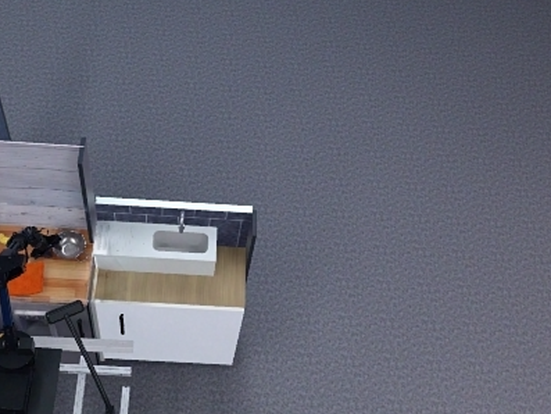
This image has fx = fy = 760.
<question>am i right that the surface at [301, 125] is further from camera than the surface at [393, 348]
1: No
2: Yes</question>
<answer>2: Yes</answer>
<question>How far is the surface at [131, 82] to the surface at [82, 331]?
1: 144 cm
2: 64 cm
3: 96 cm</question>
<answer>1: 144 cm</answer>
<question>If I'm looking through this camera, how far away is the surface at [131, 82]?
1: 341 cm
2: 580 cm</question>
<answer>1: 341 cm</answer>
